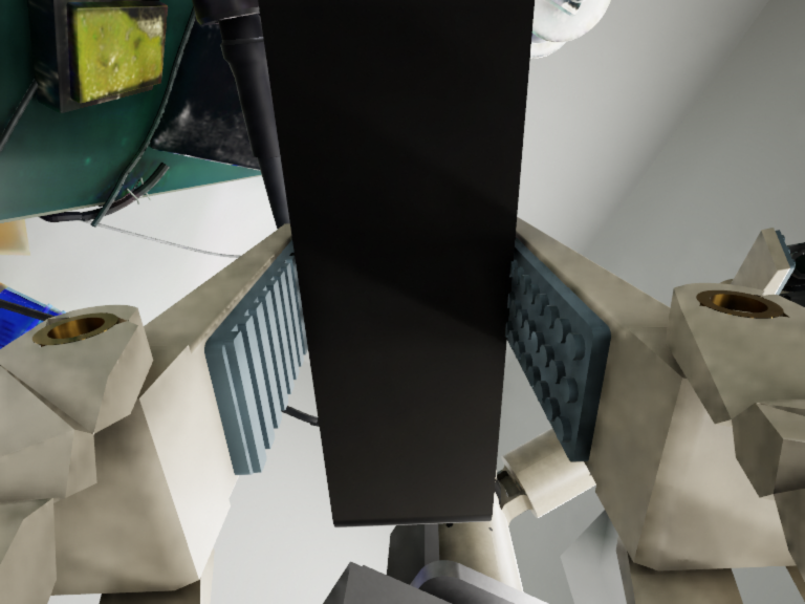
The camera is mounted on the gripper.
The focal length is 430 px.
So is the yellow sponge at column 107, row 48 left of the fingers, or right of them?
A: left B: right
A
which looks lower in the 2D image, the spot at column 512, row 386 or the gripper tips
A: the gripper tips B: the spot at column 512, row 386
B
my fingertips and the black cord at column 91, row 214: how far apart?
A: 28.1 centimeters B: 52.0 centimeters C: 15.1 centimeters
A
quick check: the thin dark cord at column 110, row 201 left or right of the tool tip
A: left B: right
A
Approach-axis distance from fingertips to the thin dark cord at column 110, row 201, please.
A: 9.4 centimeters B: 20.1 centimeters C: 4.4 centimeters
B
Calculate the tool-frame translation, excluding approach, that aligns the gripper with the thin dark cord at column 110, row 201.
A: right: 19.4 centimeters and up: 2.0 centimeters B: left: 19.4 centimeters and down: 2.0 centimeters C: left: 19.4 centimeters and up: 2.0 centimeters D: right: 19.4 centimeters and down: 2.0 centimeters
B
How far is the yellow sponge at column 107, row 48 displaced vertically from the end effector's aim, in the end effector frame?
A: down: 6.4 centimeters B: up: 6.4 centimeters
B
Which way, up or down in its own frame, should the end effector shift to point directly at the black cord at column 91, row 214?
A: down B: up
A
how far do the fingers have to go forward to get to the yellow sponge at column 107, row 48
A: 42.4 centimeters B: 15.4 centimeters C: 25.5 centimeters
B
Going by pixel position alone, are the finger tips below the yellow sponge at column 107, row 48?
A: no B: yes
B
